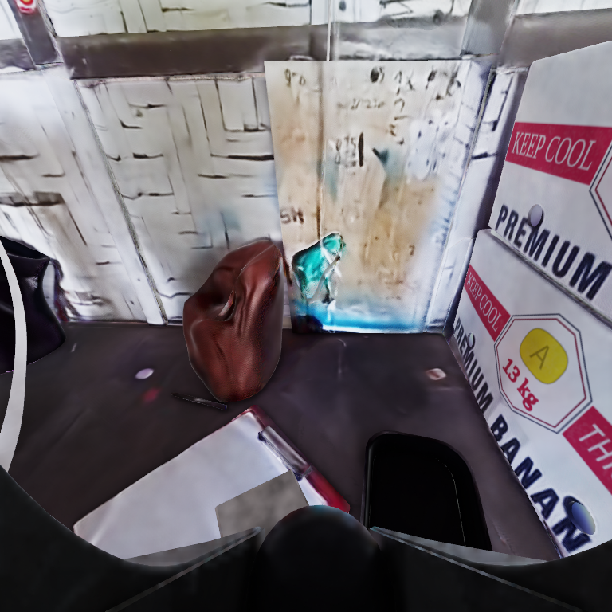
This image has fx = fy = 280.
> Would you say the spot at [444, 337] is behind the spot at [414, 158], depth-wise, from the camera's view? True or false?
True
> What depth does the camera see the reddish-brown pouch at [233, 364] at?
Its depth is about 0.478 metres.
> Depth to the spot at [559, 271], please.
0.324 metres, roughly.
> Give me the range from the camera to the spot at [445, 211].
I'd estimate 0.499 metres.
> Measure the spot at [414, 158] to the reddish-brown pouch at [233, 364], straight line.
Around 0.452 metres, point to point.
